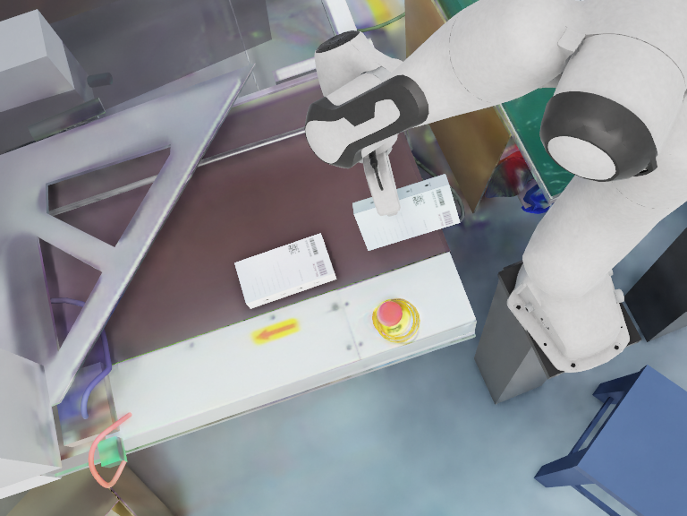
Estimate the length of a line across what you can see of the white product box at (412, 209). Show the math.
True size ~ 16.0 cm
Opposite edges: (359, 227), (453, 197)
Size in pixels = sqrt((453 - 359)**2 + (227 - 197)**2) = 99 px
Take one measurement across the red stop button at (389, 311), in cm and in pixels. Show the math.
True size ~ 4.4 cm
Opposite edges: (389, 301), (389, 326)
Size in pixels = 326 - 301 = 25 px
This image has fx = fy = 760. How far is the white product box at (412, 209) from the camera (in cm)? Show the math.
Distance from the camera = focal length * true size / size in pixels = 760 * 16.0 / 99 = 122.8 cm
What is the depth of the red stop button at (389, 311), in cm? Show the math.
Distance from the camera = focal length * true size / size in pixels = 760 * 4.4 / 25 = 133.8 cm
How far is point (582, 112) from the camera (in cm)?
67.5
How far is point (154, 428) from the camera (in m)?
1.292
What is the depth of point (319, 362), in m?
1.297
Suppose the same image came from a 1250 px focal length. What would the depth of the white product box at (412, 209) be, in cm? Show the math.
Distance from the camera = focal length * true size / size in pixels = 1250 * 16.0 / 99 = 202.0 cm
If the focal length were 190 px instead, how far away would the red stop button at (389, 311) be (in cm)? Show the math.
Distance from the camera = focal length * true size / size in pixels = 190 * 4.4 / 25 = 33.4 cm
